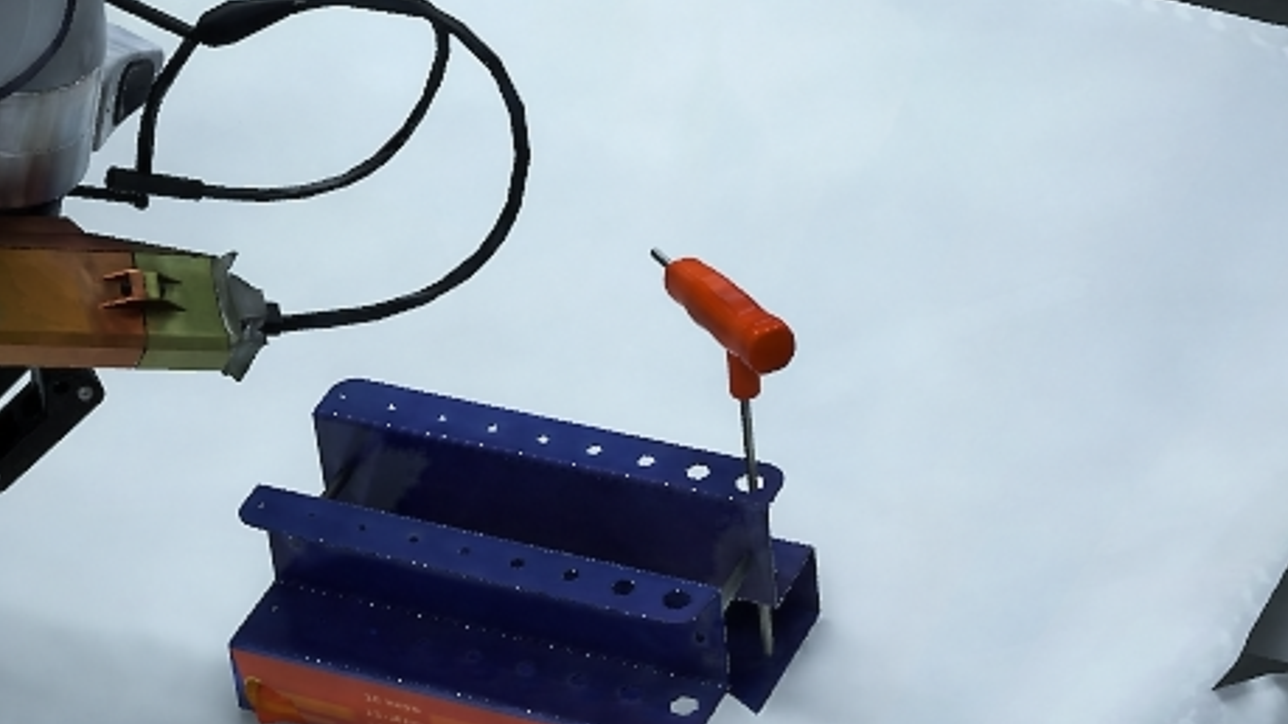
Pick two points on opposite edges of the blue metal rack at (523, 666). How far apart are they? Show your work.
Actual size ≈ 20.5 cm
Opposite edges: (269, 543), (799, 649)
Apparent size = √((799 - 269)² + (649 - 543)²) = 540 px
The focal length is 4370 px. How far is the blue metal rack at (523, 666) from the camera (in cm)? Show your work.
Depth = focal length · actual size / apparent size = 4370 · 20.5 / 540 = 165.9 cm
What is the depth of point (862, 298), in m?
1.833
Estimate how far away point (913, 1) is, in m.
2.003
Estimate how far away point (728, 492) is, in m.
1.607
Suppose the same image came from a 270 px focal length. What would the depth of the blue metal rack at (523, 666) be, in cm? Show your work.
Depth = focal length · actual size / apparent size = 270 · 20.5 / 540 = 10.2 cm
